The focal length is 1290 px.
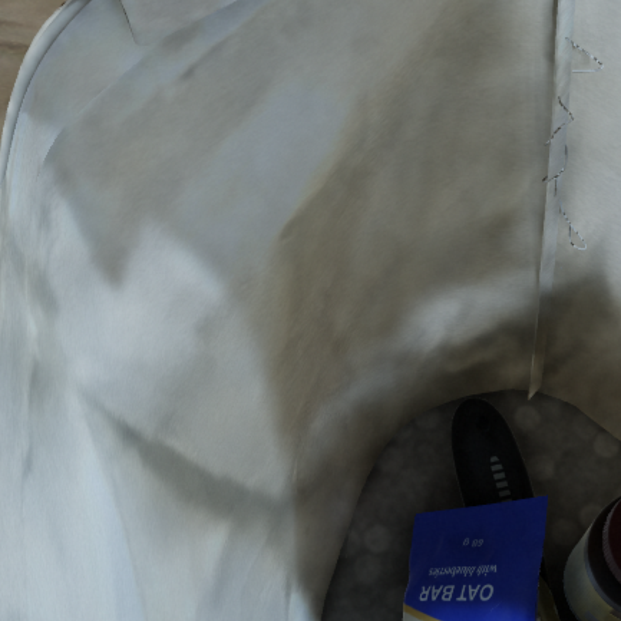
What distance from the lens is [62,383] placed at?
0.944ft

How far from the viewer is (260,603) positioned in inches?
18.70

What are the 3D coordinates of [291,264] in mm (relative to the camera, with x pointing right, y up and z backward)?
(-6, 14, -392)

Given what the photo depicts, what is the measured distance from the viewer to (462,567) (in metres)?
0.494

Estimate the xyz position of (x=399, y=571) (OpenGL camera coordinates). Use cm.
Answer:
(3.8, -11.0, -53.9)

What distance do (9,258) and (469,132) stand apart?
19.6cm

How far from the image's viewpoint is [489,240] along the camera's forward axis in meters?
0.468

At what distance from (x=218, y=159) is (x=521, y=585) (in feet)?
0.733

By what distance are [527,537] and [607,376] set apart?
0.093 meters

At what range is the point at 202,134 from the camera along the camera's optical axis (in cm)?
31.8

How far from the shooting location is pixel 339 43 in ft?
1.068

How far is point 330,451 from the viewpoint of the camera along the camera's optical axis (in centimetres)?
51.2

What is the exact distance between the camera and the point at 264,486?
45.2 centimetres

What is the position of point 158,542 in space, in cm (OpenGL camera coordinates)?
(-4.2, -6.5, -36.0)

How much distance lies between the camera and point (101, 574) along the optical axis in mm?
283
